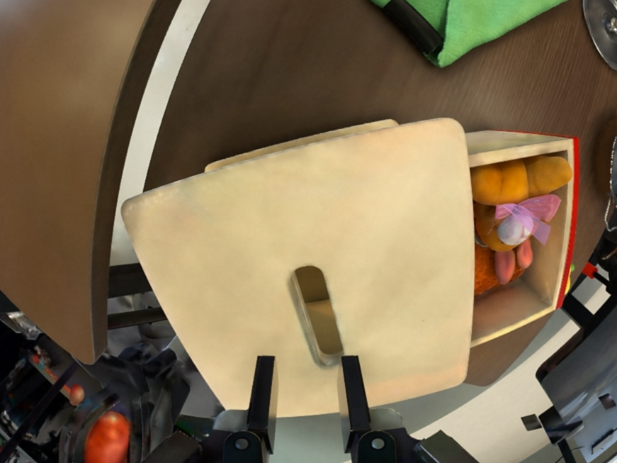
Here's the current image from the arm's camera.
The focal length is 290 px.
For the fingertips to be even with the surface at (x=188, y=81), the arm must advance 6 in.
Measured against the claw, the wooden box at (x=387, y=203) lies right.
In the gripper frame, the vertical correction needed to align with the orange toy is 3 in up.
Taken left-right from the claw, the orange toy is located 4 in to the right.
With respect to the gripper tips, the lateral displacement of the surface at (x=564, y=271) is 6 in to the right.
